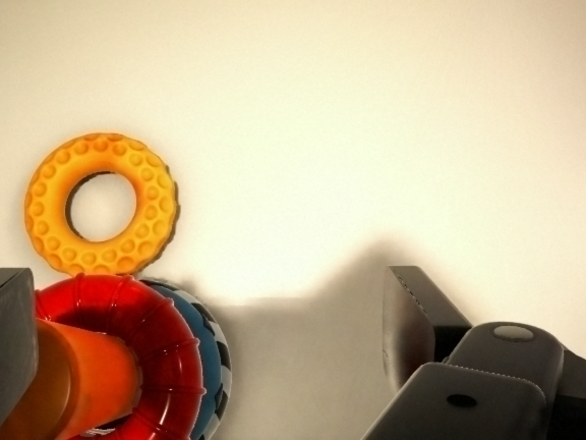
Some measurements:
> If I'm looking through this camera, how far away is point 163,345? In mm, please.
268 mm
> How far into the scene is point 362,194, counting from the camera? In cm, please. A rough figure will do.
40 cm
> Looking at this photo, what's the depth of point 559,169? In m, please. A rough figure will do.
0.41 m
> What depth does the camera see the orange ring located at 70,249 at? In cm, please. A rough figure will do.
36 cm
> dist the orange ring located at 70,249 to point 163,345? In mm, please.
122 mm
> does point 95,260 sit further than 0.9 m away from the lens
No
